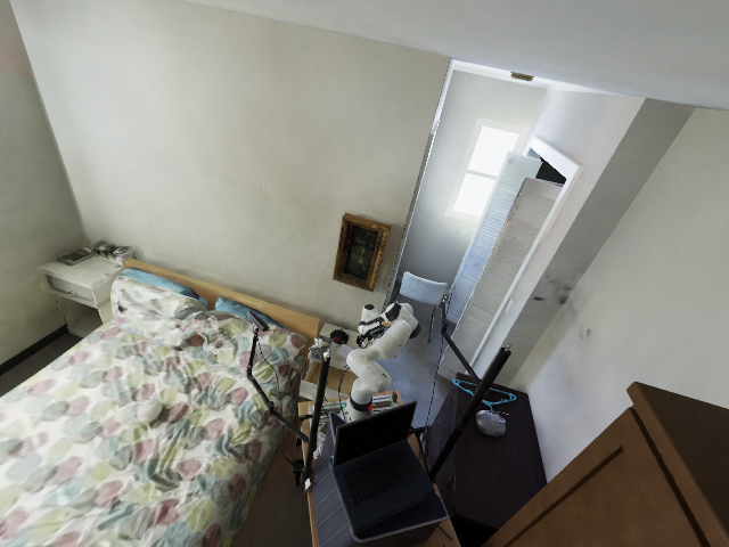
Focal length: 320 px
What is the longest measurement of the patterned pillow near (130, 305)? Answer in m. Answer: 0.67 m
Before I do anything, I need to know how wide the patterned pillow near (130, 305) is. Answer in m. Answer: 0.37 m
